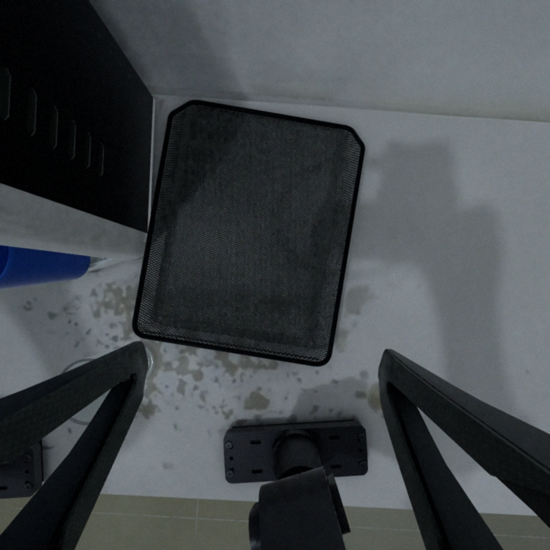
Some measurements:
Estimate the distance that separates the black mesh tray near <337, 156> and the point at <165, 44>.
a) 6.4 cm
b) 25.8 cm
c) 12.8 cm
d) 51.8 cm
b
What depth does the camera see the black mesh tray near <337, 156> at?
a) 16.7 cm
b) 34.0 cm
b
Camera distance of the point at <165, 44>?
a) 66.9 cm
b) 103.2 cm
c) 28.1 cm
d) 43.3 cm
c
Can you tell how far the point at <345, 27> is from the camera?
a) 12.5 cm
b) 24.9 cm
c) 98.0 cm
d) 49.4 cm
b
